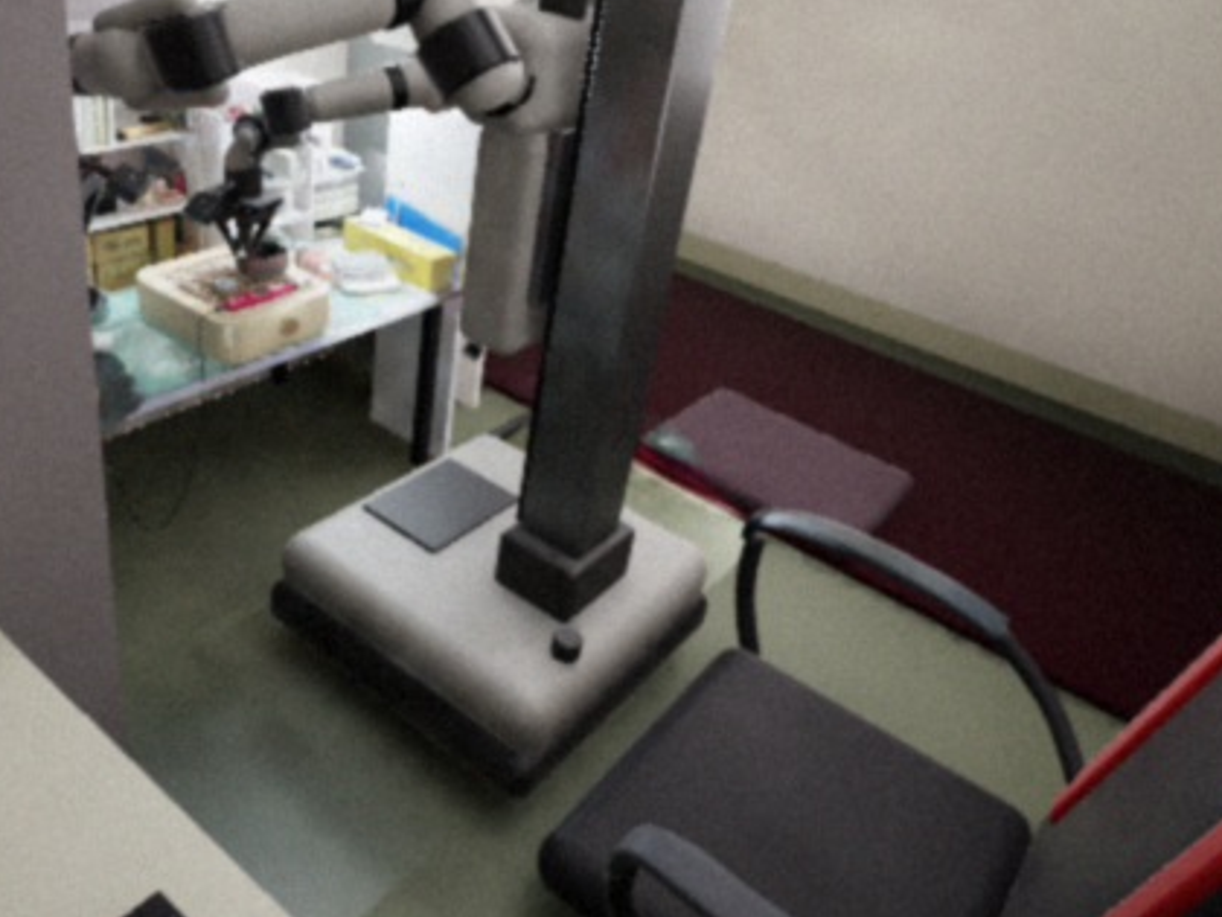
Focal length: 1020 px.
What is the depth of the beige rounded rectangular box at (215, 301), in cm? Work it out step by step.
True size: about 28.2 cm
Endpoints: (136, 276), (319, 334)
Apparent size = sqrt((319 - 136)^2 + (334 - 276)^2) = 192 px
Distance = focal length * true size / apparent size = 1020 * 28.2 / 192 = 149.8 cm
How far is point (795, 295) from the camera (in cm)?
299.8
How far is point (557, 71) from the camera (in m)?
1.144
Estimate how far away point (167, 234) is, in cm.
167.9
